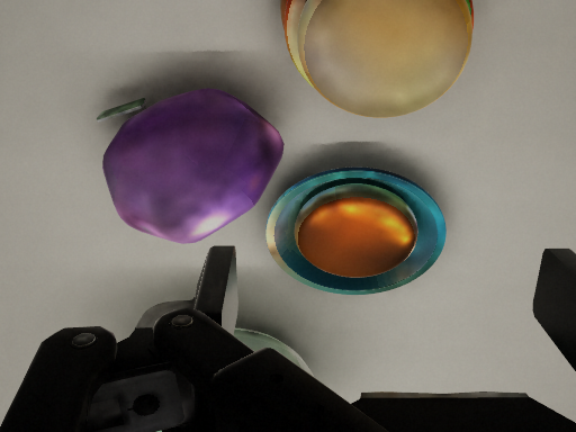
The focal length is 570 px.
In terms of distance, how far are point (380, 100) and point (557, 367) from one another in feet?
0.997

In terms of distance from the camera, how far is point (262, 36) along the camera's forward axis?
0.257m

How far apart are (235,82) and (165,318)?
0.179 m

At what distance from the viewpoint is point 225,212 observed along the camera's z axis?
24.9cm

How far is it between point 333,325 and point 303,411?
317 millimetres

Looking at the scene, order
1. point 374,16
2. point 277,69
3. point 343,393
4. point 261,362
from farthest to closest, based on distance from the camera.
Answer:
1. point 343,393
2. point 277,69
3. point 374,16
4. point 261,362

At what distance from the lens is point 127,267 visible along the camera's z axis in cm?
36.3

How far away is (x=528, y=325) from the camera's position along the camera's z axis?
0.392 meters

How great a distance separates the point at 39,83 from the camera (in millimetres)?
277

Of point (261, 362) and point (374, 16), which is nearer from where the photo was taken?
point (261, 362)

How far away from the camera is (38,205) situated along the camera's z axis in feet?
1.081

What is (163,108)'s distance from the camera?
0.253 metres

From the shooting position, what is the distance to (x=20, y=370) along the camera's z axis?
44.6cm

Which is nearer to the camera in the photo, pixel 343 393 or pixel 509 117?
pixel 509 117

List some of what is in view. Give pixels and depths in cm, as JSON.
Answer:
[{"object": "purple toy vegetable", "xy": [196, 185], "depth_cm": 23.9}, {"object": "shiny orange disc", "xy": [381, 235], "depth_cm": 31.1}]

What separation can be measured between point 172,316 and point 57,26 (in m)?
0.193

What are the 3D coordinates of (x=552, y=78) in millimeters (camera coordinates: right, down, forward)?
(124, -65, 267)

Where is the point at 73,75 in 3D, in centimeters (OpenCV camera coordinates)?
(-10.3, -6.7, 27.3)
